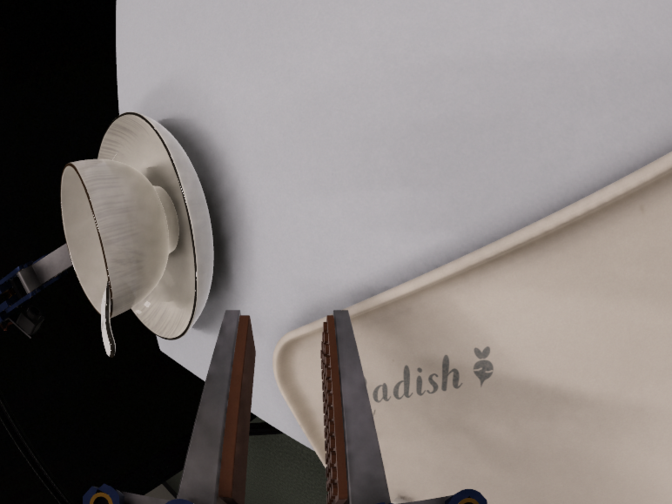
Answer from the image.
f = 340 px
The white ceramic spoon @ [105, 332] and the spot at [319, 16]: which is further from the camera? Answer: the white ceramic spoon @ [105, 332]
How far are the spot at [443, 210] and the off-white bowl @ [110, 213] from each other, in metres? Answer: 0.169 metres
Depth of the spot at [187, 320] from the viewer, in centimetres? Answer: 23.1 centimetres
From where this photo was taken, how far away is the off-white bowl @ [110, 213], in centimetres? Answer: 15.8 centimetres
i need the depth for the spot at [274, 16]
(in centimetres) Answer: 14.7 centimetres
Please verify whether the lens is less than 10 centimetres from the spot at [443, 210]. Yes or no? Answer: no
